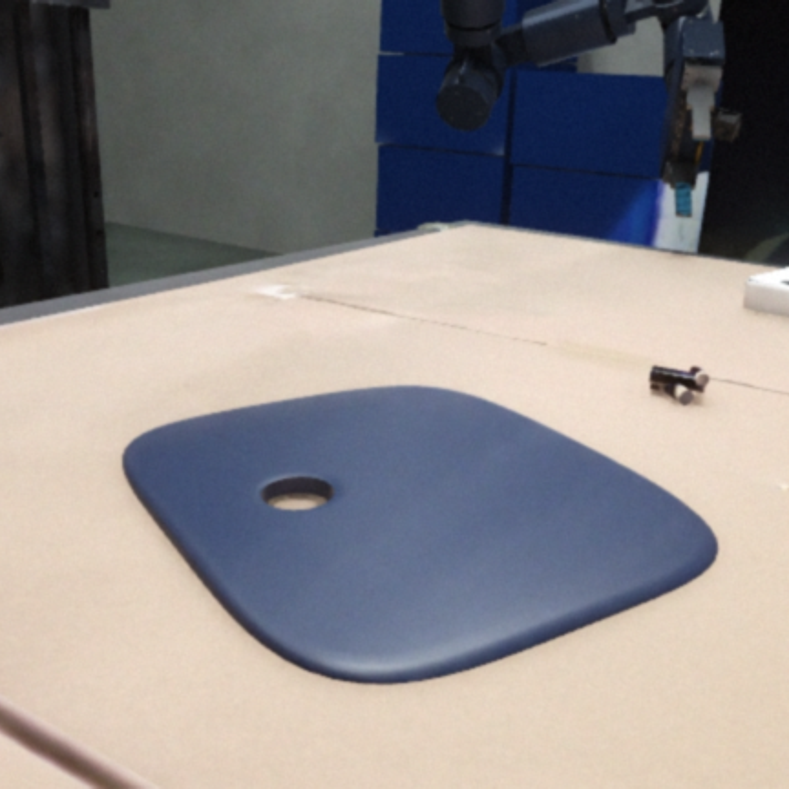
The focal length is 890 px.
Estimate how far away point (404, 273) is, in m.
0.841
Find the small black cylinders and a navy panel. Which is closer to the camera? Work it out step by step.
Small black cylinders: at (667, 377), depth ≈ 53.1 cm
Navy panel: at (574, 543), depth ≈ 34.0 cm
Compare the depths: 34.0 < 53.1
Closer: navy panel
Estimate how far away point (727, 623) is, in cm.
30.8
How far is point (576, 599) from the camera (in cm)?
30.8
